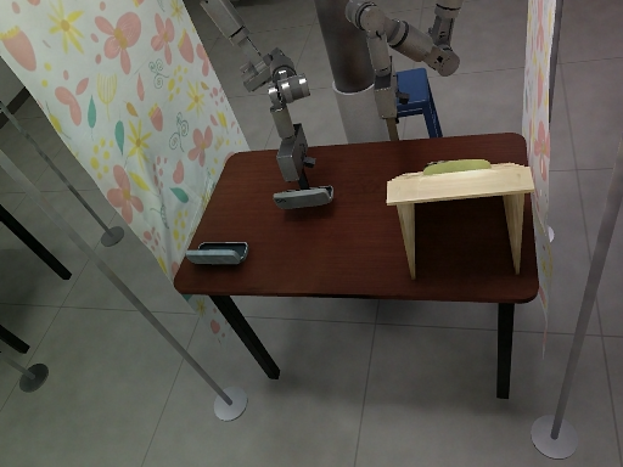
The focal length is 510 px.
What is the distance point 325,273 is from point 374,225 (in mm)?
203

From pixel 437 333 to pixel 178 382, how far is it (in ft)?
3.60

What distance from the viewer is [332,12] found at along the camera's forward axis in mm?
1480

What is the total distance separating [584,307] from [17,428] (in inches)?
90.30

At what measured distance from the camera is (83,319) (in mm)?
2555

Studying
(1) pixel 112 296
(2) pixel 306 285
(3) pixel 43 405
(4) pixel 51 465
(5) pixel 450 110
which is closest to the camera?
(2) pixel 306 285

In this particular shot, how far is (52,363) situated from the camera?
2423 mm

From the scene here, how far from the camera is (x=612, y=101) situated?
2.58 m

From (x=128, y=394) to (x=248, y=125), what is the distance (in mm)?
1787

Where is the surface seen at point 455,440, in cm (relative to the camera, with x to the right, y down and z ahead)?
(48.9, 70.4, 174.1)

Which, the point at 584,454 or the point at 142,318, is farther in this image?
the point at 142,318

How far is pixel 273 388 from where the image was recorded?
2042mm

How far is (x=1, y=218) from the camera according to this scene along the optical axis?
7.883ft

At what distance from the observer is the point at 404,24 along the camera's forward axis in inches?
50.59

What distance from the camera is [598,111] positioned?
2561 millimetres

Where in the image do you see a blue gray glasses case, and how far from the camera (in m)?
(229, 252), 1.440 m

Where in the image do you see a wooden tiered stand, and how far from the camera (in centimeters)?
(515,180), 105.6 centimeters

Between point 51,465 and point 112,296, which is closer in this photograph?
point 51,465

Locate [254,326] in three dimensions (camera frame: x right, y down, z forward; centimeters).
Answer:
(-24.9, 41.0, 225.8)
